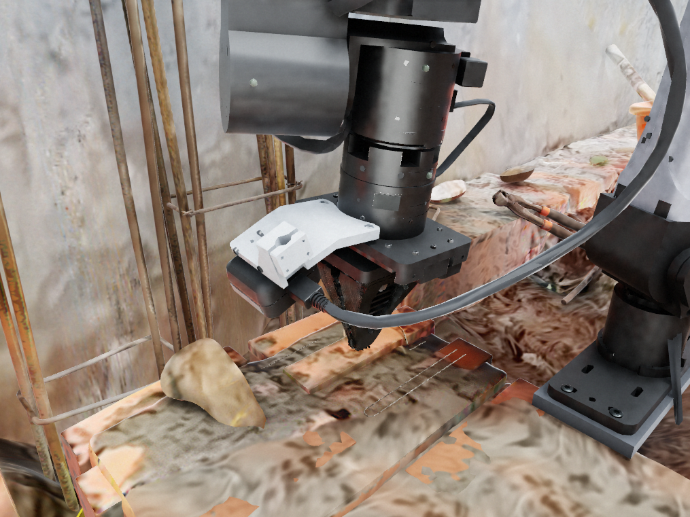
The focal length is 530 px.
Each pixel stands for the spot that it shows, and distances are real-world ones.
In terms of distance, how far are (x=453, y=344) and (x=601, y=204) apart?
18.2cm

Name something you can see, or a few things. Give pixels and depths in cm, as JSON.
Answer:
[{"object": "rusty steel rebar cage", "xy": [293, 187], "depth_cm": 58.1}, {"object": "brown stone", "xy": [200, 382], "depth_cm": 41.6}, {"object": "flat oval stone", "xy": [523, 173], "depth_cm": 92.5}]

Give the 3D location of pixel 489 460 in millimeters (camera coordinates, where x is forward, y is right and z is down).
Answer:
(389, 107, 149)

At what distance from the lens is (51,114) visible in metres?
0.488

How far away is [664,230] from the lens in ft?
1.217

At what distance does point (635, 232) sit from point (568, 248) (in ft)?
0.573

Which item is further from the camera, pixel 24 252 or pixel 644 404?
pixel 24 252

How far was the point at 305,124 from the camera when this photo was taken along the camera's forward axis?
27.1 cm

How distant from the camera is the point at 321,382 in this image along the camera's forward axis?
0.445 meters

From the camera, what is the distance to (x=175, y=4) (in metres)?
0.448

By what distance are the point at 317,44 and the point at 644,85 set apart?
3.584 ft

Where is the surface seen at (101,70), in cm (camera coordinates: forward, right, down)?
(45.4, -20.9, -16.1)

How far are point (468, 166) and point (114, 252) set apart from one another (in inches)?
25.43

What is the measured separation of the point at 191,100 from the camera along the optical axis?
1.586 ft

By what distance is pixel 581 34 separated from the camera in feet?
3.619

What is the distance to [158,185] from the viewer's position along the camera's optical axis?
470 mm

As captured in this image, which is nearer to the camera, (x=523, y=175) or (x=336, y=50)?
(x=336, y=50)

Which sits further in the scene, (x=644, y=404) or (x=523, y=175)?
(x=523, y=175)
